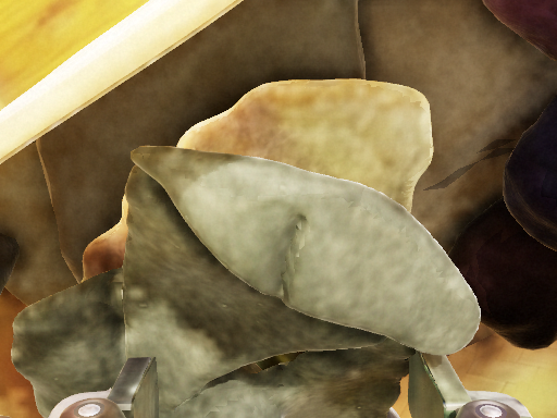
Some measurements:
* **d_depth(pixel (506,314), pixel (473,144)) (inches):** 2.1
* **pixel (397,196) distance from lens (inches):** 7.6
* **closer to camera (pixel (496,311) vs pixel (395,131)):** pixel (395,131)
